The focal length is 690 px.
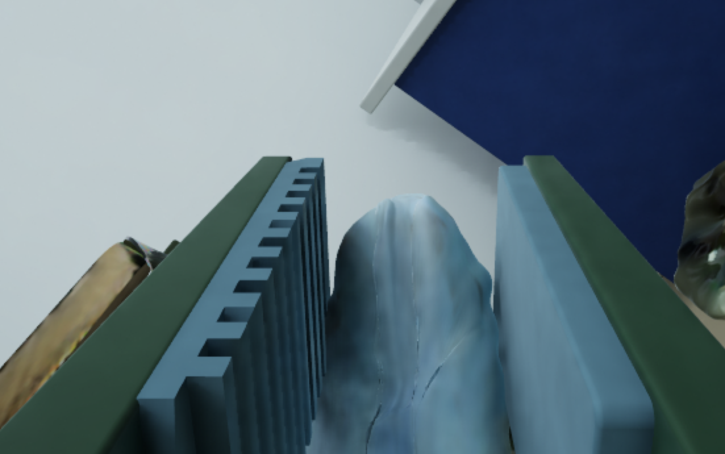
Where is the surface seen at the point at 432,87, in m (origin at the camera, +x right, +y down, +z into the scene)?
(0.133, -0.265, 1.290)

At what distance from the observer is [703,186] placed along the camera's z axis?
1.019 metres

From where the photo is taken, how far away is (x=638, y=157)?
1253 mm

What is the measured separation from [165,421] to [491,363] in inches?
1.69

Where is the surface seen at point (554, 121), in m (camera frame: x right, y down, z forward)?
(0.359, -0.197, 1.259)

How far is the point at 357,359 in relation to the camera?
0.080m

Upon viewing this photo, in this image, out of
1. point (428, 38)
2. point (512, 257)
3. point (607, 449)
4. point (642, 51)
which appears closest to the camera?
point (607, 449)

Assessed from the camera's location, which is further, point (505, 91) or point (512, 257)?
point (505, 91)

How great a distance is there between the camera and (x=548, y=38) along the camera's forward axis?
3.820 ft

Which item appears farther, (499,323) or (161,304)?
(499,323)

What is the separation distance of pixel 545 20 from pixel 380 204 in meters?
1.164

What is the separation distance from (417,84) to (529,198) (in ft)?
4.138

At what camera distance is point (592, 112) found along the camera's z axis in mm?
1225

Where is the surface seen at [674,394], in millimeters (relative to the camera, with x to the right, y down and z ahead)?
(16, 9, 35)

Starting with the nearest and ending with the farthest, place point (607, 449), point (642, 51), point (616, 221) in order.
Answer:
1. point (607, 449)
2. point (642, 51)
3. point (616, 221)

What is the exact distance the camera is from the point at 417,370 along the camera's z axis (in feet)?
0.232

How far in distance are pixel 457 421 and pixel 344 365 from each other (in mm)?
18

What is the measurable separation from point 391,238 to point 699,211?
107.8cm

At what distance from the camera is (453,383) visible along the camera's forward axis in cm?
6.9

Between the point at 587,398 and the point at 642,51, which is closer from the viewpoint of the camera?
the point at 587,398

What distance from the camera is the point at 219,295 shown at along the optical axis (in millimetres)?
48

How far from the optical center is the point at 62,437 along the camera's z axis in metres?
0.034

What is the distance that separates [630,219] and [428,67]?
1.653 feet
